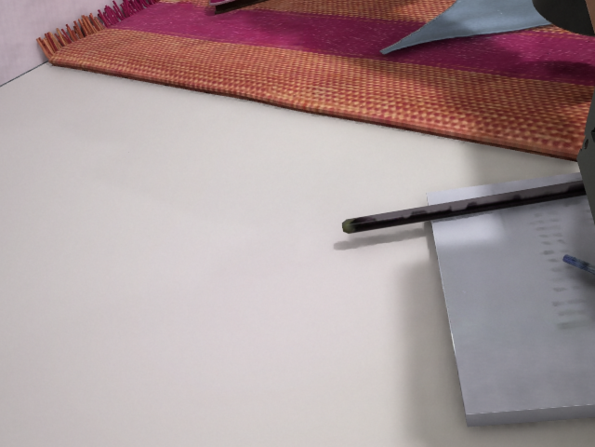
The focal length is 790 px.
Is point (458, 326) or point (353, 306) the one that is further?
point (353, 306)

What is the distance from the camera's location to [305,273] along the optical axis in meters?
0.457

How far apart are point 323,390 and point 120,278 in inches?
6.90

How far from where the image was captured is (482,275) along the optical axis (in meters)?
0.408

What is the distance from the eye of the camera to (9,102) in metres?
0.797

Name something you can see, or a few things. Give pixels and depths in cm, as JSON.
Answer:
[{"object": "black pencil", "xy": [560, 194], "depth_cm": 44.2}]

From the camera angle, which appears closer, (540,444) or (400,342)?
(540,444)

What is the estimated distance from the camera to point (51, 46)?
2.856ft

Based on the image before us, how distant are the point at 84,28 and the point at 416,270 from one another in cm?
60.4

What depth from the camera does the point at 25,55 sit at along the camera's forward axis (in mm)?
859

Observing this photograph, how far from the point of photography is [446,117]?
0.553 meters

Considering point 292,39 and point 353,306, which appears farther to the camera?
point 292,39

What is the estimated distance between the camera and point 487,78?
0.591 meters

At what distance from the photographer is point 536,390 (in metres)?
0.338

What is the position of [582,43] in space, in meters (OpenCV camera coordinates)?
(0.221, -0.139, 0.609)

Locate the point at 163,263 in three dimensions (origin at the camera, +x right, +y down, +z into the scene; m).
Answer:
(-0.085, 0.025, 0.498)

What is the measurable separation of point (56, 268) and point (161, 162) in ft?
0.435

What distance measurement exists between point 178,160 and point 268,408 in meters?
0.283
